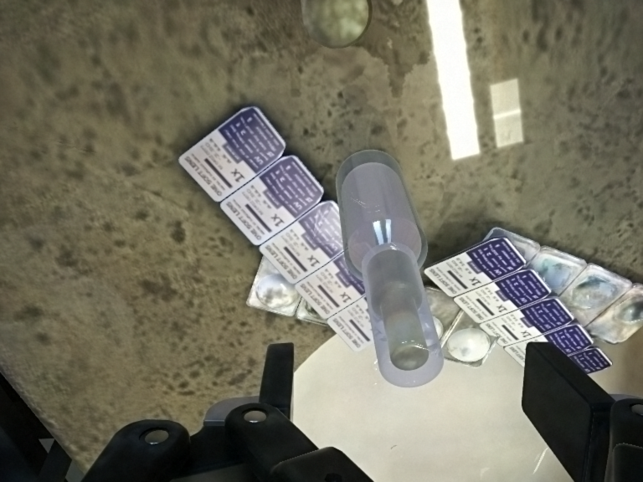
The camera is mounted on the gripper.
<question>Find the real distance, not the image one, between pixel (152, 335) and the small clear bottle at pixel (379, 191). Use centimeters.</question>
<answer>around 17.5 centimetres</answer>
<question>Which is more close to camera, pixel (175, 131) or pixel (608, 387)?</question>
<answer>pixel (175, 131)</answer>
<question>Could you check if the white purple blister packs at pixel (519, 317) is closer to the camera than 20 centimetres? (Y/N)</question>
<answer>N</answer>
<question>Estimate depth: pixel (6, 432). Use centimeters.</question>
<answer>around 38.4 centimetres</answer>
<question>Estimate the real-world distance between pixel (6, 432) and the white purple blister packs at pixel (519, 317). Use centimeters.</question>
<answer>around 34.1 centimetres</answer>
